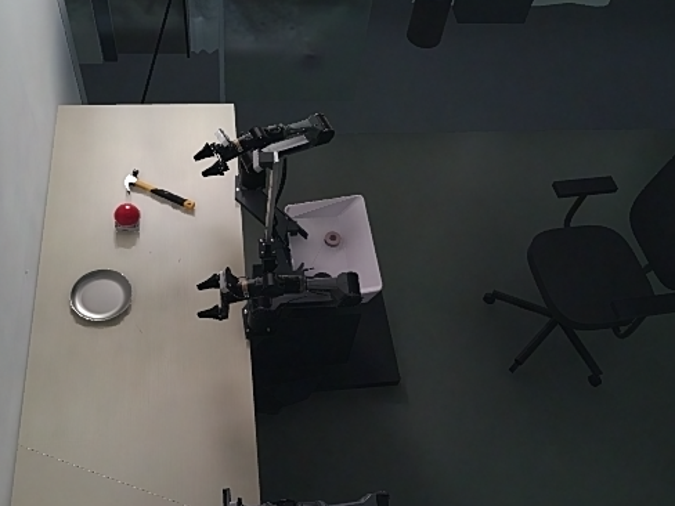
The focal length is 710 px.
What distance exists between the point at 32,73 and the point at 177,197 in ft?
2.099

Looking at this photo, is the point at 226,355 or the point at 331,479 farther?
the point at 331,479

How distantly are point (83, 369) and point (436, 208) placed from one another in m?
2.116

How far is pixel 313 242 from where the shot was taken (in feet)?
8.498

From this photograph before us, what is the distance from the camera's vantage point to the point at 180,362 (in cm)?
222.0

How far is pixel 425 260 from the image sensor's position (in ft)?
11.523

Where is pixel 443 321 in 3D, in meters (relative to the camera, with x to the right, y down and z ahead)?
(0.494, 0.321, 3.319)

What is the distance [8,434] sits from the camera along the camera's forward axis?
6.329 feet

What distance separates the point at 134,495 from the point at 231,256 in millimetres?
876

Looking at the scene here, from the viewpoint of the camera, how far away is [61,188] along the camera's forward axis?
8.412ft

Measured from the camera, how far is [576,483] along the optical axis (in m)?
2.938

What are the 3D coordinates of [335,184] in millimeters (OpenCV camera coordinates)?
(-12, -358, 3730)

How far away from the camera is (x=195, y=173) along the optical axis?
8.798 feet

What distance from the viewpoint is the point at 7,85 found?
6.896 ft

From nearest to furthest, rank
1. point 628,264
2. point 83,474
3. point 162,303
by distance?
point 83,474 → point 162,303 → point 628,264

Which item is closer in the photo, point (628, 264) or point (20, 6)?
point (20, 6)

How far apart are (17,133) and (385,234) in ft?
6.191
